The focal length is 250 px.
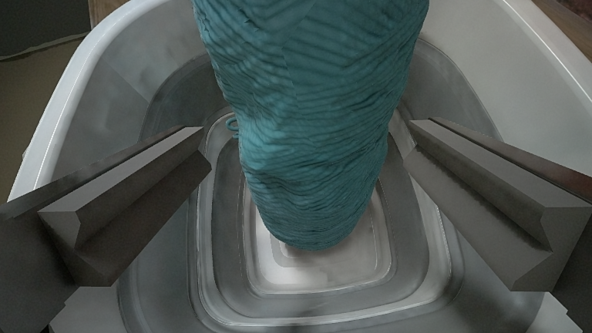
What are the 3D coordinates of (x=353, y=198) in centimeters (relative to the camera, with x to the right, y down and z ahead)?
(3.9, 2.2, 16.8)

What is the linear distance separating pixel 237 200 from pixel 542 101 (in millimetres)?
235

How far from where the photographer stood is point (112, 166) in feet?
0.211

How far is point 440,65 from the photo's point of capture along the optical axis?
166mm

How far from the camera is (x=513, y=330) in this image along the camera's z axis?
3.98 inches

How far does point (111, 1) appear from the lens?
0.492 meters

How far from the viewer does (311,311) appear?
0.183m

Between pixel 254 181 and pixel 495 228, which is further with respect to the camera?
pixel 254 181

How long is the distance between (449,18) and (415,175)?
0.395 ft

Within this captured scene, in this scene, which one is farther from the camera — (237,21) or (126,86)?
(126,86)

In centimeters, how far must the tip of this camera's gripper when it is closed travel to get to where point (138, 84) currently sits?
11.2

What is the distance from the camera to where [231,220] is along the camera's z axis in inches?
9.43

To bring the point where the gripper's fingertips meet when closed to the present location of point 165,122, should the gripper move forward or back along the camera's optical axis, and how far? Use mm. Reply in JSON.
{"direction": "forward", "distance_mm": 53}

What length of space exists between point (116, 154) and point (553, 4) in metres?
0.637

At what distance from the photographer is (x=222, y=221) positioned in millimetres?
222

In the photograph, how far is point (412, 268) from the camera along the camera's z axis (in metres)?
0.199

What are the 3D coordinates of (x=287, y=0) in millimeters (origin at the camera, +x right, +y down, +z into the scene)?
(-3, -54, 81)

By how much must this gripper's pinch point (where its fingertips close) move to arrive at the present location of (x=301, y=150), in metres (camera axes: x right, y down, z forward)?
(-0.001, 0.007, 0.008)

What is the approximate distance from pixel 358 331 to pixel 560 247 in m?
0.122

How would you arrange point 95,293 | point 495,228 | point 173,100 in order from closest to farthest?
point 495,228, point 95,293, point 173,100

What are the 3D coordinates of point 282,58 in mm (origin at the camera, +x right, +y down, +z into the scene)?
(-5, -41, 95)

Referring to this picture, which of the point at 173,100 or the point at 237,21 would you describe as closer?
the point at 237,21

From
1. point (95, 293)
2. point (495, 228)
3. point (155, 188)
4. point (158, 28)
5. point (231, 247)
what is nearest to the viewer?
point (495, 228)

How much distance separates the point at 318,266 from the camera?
0.261 m

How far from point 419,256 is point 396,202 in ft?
0.172

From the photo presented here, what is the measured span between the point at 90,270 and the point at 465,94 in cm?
19.0

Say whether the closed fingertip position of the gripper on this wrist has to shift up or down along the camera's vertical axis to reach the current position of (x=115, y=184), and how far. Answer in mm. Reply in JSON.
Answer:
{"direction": "down", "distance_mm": 19}
